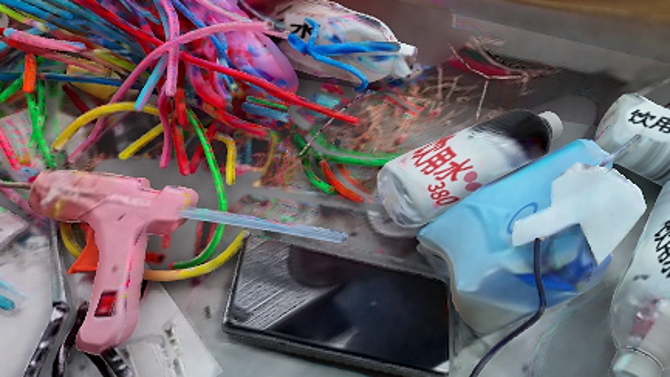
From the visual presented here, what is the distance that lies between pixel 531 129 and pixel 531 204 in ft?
0.246

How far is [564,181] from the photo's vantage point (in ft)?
1.096

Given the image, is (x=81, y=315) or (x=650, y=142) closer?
(x=81, y=315)

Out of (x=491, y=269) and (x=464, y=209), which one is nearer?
(x=491, y=269)

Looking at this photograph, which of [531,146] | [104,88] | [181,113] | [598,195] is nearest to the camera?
[598,195]

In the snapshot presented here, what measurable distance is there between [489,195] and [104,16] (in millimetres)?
317

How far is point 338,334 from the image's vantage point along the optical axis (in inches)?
13.77

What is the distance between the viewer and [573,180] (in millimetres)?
334

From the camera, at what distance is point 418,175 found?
0.361 metres

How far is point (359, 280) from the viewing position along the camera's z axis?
36.8 cm

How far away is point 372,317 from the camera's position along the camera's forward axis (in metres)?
0.357

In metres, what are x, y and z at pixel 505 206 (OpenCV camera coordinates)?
(0.124, 0.013, 0.358)

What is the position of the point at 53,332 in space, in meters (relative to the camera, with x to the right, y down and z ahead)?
(-0.169, 0.087, 0.331)

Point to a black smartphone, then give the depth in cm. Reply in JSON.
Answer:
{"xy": [344, 286], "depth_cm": 36.5}

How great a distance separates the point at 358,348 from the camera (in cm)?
34.7

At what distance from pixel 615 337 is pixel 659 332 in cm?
3.2

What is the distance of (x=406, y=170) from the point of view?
0.363 metres

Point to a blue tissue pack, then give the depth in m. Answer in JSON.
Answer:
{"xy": [584, 213], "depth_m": 0.337}

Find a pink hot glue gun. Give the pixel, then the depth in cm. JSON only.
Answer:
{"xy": [121, 229], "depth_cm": 33.8}

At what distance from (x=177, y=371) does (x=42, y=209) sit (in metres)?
0.137
